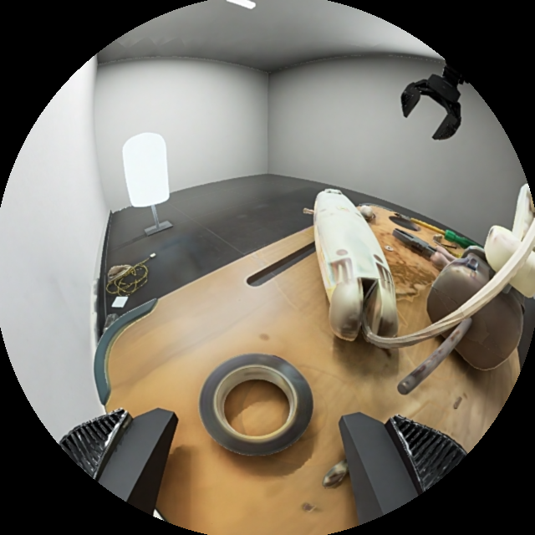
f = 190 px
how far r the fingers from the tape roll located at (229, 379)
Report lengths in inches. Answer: Roughly 0.7 in
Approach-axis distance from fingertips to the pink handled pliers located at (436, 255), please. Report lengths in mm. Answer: Roughly 127 mm
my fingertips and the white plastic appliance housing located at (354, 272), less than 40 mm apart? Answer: No
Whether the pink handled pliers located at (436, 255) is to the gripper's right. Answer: Yes
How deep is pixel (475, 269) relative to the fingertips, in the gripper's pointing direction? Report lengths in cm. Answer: Roughly 1.3 cm
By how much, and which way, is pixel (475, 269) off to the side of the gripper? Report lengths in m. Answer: 0.153 m right
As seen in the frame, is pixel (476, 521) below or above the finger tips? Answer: Below
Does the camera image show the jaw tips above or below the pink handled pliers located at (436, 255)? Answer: Below
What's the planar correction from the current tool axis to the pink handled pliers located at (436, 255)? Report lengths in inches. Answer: 9.5 in right; 2.1 in up
